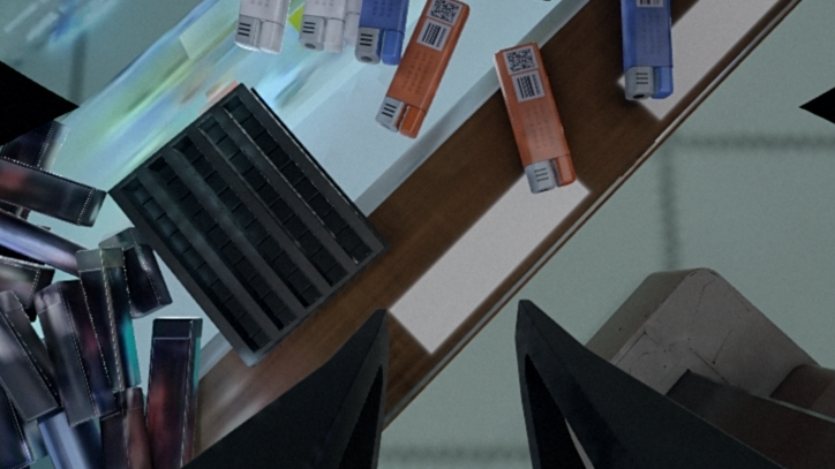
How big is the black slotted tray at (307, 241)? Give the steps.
Real span ≈ 12.4 cm
Edge pixels: (173, 137), (321, 308)
Apparent span = √((321 - 173)² + (308 - 137)²) = 226 px
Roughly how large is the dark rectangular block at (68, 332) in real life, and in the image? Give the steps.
Real span ≈ 6.9 cm
Edge pixels: (54, 282), (93, 419)
Apparent span = √((93 - 54)² + (419 - 282)²) = 142 px
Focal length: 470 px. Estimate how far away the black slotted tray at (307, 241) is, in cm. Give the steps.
Depth = focal length · real span / apparent span = 470 · 12.4 / 226 = 25.8 cm
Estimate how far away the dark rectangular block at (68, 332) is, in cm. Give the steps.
Depth = focal length · real span / apparent span = 470 · 6.9 / 142 = 22.8 cm
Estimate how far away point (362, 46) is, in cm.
24.7
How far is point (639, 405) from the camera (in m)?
0.070
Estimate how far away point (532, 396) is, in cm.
11.1
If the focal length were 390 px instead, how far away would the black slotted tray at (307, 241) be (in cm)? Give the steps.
Depth = focal length · real span / apparent span = 390 · 12.4 / 226 = 21.4 cm
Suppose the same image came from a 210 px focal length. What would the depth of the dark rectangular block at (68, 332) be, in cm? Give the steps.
Depth = focal length · real span / apparent span = 210 · 6.9 / 142 = 10.2 cm
